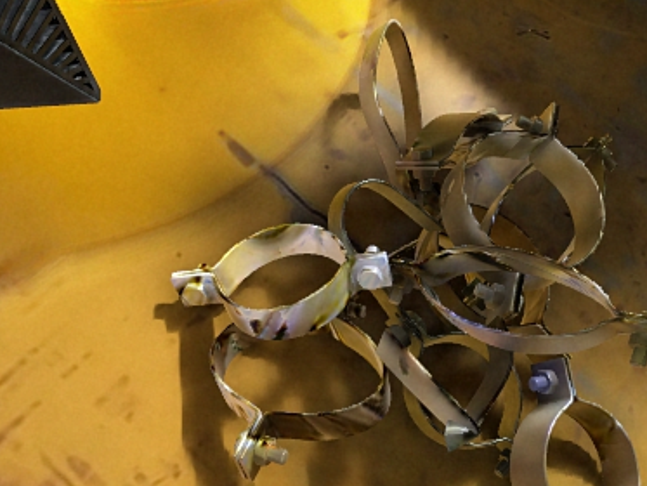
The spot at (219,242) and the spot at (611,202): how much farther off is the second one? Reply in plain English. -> Along the optical axis, the spot at (611,202) is offset behind the spot at (219,242) by 0.058 m.
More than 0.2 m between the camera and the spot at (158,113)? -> Yep.
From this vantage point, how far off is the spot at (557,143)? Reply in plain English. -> The camera is separated from the spot at (557,143) by 0.348 m.
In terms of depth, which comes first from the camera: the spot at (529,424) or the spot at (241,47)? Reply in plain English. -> Depth-wise, of the spot at (529,424) and the spot at (241,47), the nearer is the spot at (529,424).
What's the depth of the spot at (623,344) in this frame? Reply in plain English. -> In this image, the depth of the spot at (623,344) is roughly 0.376 m.
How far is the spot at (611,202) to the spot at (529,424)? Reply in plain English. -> The spot at (611,202) and the spot at (529,424) sit about 0.163 m from each other.
